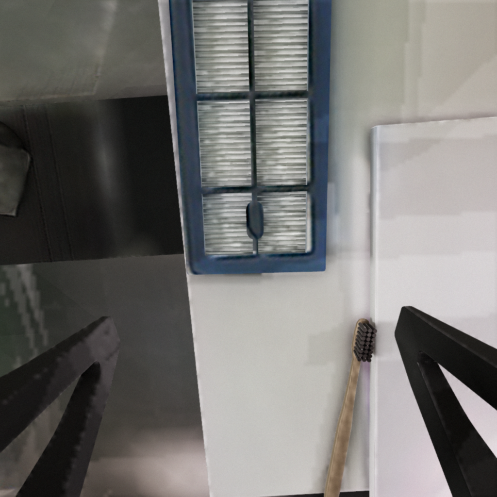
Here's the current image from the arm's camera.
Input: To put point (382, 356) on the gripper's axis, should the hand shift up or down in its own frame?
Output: down
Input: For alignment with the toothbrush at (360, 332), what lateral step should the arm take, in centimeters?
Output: 7.3 centimeters to the right
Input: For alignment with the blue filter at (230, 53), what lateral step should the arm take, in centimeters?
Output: 1.1 centimeters to the left
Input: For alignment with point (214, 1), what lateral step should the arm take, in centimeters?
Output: 2.0 centimeters to the left
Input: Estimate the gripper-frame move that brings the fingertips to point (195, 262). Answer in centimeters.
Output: 3.4 centimeters to the left, 2.7 centimeters down, 8.1 centimeters forward
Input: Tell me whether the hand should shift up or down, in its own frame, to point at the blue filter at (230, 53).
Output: up
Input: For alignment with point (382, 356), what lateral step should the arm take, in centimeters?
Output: 9.0 centimeters to the right
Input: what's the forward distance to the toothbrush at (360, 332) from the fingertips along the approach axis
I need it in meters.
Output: 0.068 meters
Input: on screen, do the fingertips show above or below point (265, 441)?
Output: above
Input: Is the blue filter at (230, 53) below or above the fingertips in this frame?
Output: above
